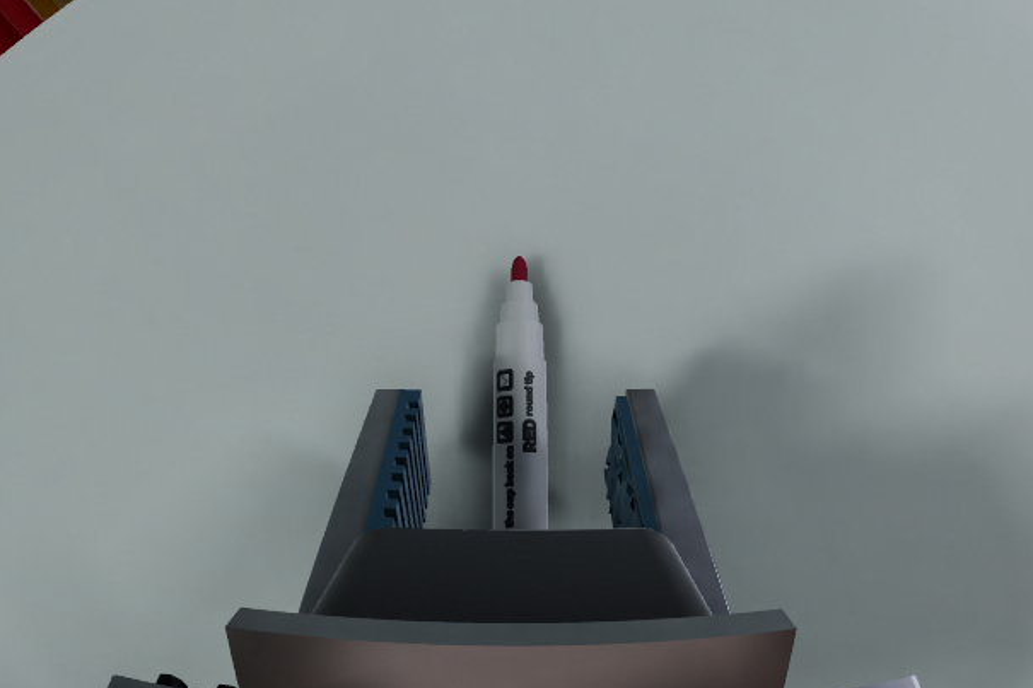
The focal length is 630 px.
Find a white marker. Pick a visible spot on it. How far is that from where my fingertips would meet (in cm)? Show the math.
Where the fingertips would meet: pixel (515, 439), depth ≈ 12.6 cm
White marker: pixel (525, 384), depth ≈ 14.2 cm
Ahead = object depth - fingertip depth = 14.2 - 12.6 = 1.6 cm
Right of the fingertips ≈ 0.2 cm
Down from the fingertips ≈ -1.0 cm
Straight-line distance = √(ahead² + right² + down²) = √(1.6² + 0.2² + (-1.0)²) = 1.9 cm
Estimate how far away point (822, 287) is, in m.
0.160
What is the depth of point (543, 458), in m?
0.141
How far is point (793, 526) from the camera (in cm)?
14.6
